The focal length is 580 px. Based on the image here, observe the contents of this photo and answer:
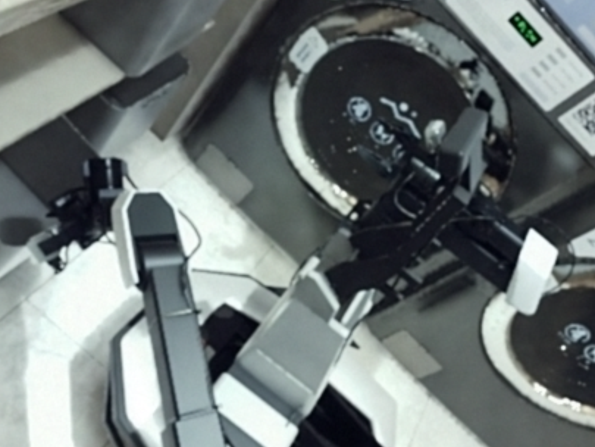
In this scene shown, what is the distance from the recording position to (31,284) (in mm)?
1308

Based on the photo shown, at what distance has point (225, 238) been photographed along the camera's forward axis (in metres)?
1.618

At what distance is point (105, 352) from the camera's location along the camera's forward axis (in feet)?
4.338

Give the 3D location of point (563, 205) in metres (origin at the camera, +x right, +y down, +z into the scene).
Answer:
(0.576, -0.039, 1.206)

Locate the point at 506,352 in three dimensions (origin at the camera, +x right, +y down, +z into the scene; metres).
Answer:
(0.546, 0.333, 1.467)

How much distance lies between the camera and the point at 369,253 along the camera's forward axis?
33.30 inches

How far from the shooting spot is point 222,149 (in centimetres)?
154.4

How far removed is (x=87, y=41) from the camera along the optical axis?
1110 millimetres

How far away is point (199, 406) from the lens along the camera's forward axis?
69.6cm

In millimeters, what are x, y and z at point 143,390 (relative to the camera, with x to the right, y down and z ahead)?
(-275, 304, 1085)

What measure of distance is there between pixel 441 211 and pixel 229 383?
0.461 m

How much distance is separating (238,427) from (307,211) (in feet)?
2.389

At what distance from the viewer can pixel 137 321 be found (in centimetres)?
115.0

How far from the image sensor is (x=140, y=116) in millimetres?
1357
